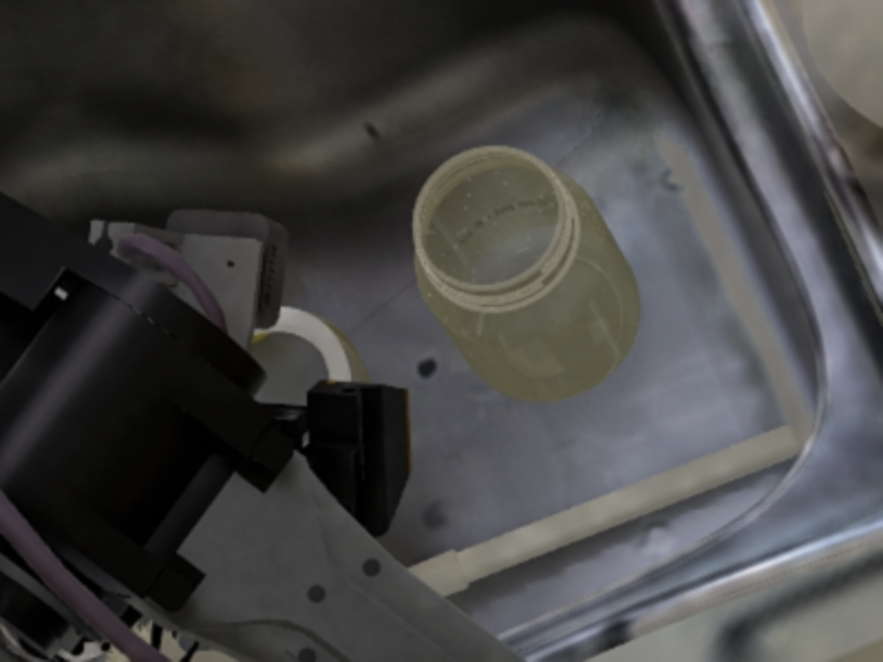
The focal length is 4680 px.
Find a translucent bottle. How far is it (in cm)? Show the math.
Pixel: (570, 279)
Opposite edges: (439, 320), (606, 224)
Span in the image = sqrt((606 - 439)**2 + (320 - 224)**2) = 193 px
Physical span ~ 7.3 cm
Depth = focal length * physical span / span in the image = 4680 * 7.3 / 193 = 177.0 cm
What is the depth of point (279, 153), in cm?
190.6
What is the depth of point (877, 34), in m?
1.585
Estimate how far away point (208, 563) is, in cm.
135.0
